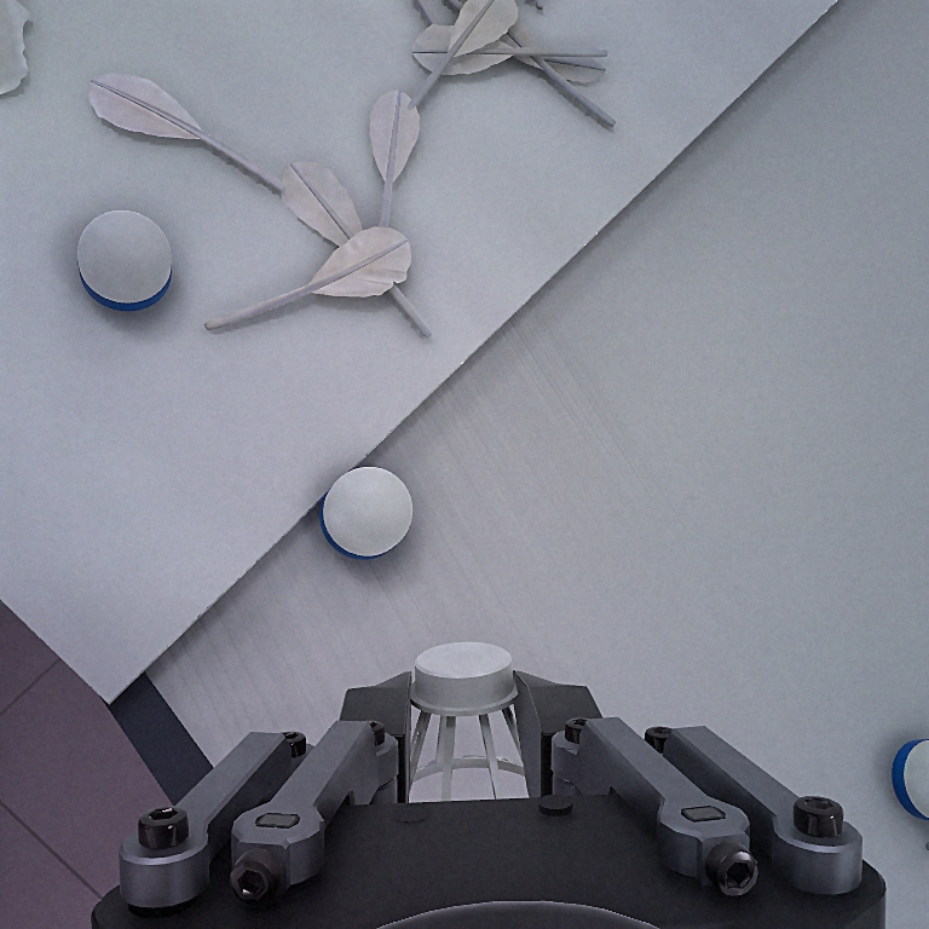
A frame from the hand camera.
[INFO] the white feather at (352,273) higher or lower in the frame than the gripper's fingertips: Higher.
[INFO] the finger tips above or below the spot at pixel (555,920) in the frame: Above.
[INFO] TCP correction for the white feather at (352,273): 1 inch to the left; 4 inches up.
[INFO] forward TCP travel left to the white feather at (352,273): 4 inches.
